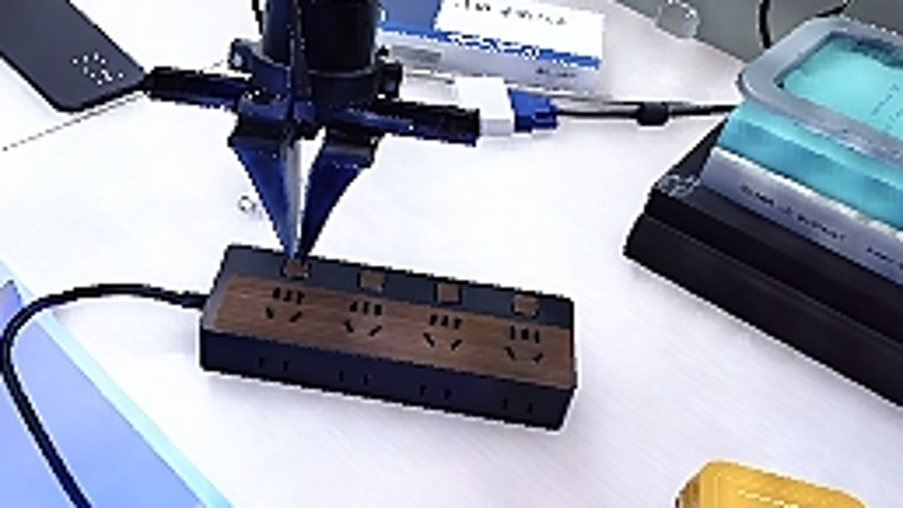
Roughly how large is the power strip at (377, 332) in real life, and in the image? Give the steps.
True span ≈ 20.9 cm
Edge pixels: (182, 300), (576, 366)
Span in the image = √((576 − 182)² + (366 − 300)²) = 399 px
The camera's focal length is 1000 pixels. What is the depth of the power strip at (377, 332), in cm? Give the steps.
Distance from the camera = focal length × true span / span in the image = 1000 × 20.9 / 399 = 52.4 cm
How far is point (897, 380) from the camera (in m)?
0.531
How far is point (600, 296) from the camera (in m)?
0.592
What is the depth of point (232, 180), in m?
0.653
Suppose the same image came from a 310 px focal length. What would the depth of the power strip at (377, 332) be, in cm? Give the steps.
Distance from the camera = focal length × true span / span in the image = 310 × 20.9 / 399 = 16.2 cm
